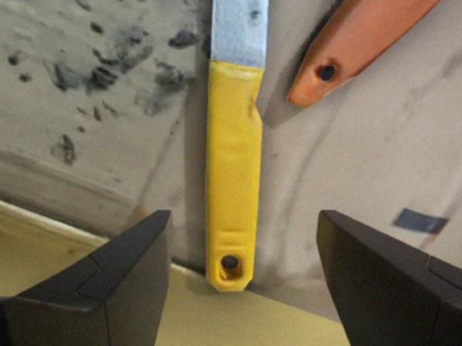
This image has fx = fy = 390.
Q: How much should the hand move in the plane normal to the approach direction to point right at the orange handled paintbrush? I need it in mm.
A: 49 millimeters right and 55 millimeters up
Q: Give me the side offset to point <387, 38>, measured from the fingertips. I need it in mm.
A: 54 millimeters right
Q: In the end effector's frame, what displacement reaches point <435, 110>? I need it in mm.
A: 86 millimeters right, 19 millimeters up and 66 millimeters forward
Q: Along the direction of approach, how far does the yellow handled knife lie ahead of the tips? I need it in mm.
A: 55 millimeters
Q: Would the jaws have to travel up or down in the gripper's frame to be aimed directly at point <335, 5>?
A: up
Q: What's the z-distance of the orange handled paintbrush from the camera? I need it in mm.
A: 138 millimeters
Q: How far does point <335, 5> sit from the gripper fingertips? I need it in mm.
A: 95 millimeters
